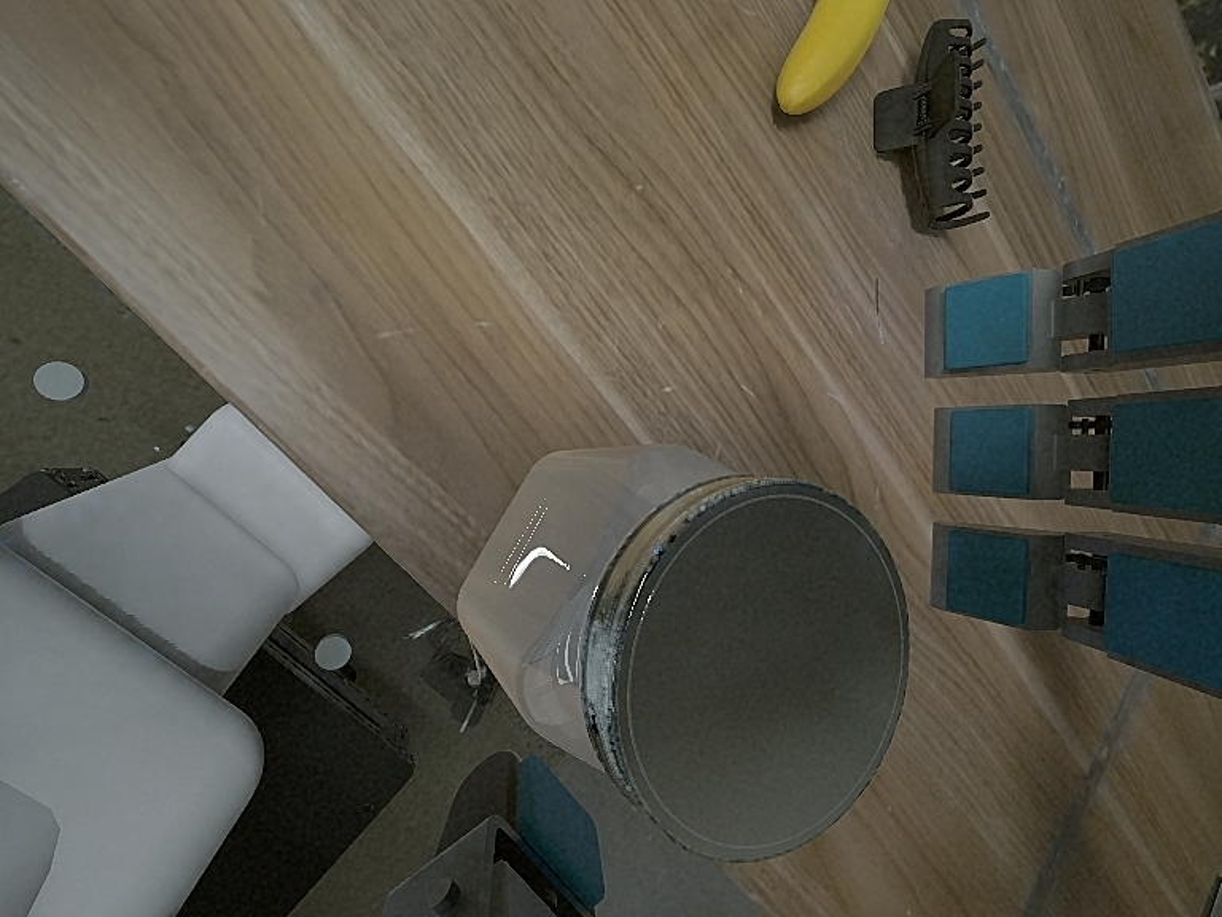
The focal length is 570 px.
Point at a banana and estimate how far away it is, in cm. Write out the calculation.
Position in the image: (847, 34)
Opposite edges: (800, 36), (856, 66)
Size in the image = √((856 − 800)² + (66 − 36)²) = 64 px
Real size ≈ 3.3 cm
Depth = focal length × real size ÷ size in the image = 570 × 3.3 ÷ 64 = 29.4 cm
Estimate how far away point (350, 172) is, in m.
0.211
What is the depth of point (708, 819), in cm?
11.8
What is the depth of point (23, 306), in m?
0.824
